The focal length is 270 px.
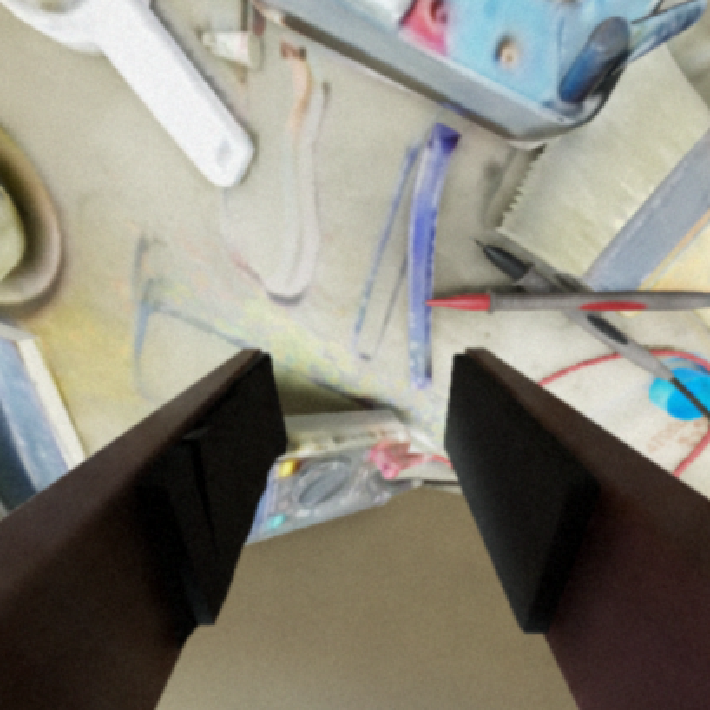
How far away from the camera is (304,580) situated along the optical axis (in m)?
0.153

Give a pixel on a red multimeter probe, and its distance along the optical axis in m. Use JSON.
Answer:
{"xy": [620, 295], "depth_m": 0.129}

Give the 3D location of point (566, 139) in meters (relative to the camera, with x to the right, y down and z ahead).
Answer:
(0.098, -0.100, 0.115)

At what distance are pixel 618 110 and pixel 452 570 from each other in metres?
0.250

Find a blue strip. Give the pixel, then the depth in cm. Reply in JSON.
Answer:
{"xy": [426, 230], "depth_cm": 14.0}

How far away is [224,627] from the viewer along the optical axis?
0.133m

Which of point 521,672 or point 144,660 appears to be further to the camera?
point 521,672

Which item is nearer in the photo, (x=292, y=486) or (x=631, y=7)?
(x=631, y=7)

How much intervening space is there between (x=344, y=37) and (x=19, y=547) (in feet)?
0.547

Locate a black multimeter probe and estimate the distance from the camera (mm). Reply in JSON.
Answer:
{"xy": [620, 348], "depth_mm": 148}

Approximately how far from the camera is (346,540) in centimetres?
17.5

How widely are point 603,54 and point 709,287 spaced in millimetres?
135

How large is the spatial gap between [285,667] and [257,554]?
49 mm

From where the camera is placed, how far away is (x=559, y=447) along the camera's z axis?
0.031 metres

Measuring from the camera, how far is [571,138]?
11.4cm

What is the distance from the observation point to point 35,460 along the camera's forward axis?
23.3cm

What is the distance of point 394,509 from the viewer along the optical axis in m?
0.199

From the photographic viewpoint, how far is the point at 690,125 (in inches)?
4.07

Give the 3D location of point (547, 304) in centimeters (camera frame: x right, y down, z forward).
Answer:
(10.2, -2.8, 13.7)

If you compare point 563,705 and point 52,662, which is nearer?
point 52,662
